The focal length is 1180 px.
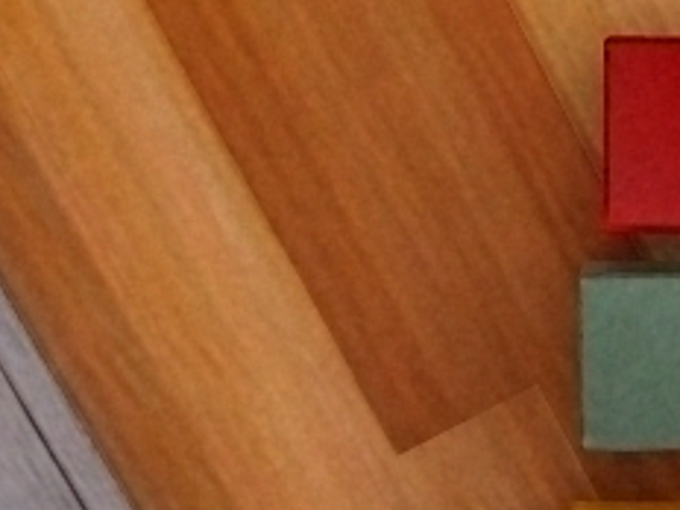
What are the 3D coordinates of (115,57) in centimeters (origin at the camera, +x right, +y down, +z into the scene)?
(-3.9, -3.6, 23.4)

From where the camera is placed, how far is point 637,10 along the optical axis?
21.1cm

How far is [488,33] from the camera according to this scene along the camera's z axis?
0.714 ft

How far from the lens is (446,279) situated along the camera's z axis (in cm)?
22.2

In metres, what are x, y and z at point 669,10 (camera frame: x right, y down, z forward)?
(0.060, -0.045, 0.210)

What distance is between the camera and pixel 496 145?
8.60 inches

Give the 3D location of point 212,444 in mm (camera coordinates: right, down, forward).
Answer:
(-23, 36, 235)

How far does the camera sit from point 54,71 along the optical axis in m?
0.236

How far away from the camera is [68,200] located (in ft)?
0.780

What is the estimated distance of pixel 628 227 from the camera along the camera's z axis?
0.184 m

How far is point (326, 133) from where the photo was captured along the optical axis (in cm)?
22.6

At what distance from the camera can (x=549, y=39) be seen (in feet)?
0.705

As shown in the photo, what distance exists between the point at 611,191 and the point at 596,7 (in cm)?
4.5
